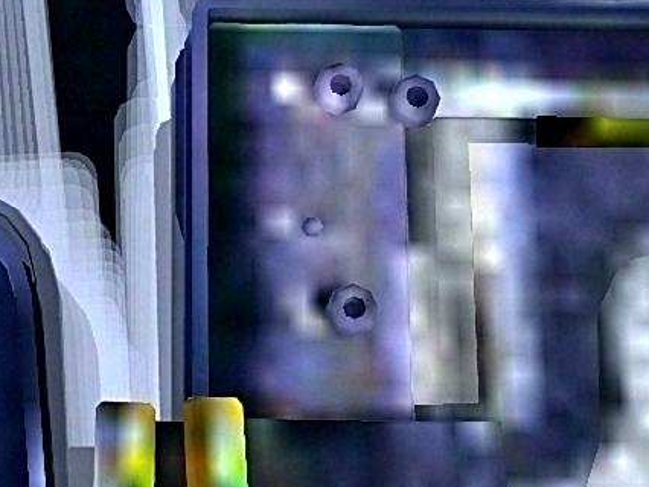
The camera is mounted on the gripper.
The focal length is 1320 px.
<question>Is the spot at pixel <433, 143> nearer to the camera than the spot at pixel <255, 464>, or the other way round?
[A] the spot at pixel <433, 143>
[B] the spot at pixel <255, 464></question>
<answer>[B] the spot at pixel <255, 464></answer>
<question>What's the depth to the spot at pixel <188, 261>?
[A] 0.20 m
[B] 0.13 m</question>
<answer>[B] 0.13 m</answer>
<question>How far away does the spot at pixel <645, 31> sit from the point where this was shot?
[A] 0.22 m
[B] 0.37 m
[C] 0.62 m
[D] 0.14 m</question>
<answer>[D] 0.14 m</answer>
<question>Please report the distance between the lens and the spot at pixel <399, 370>.
[A] 0.12 m
[B] 0.07 m</question>
<answer>[A] 0.12 m</answer>
